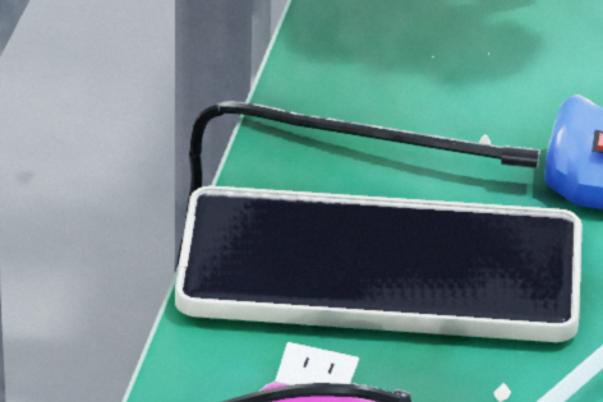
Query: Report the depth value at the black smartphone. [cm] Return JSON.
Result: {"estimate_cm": 142}
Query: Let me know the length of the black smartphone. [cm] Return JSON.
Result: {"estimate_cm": 16}
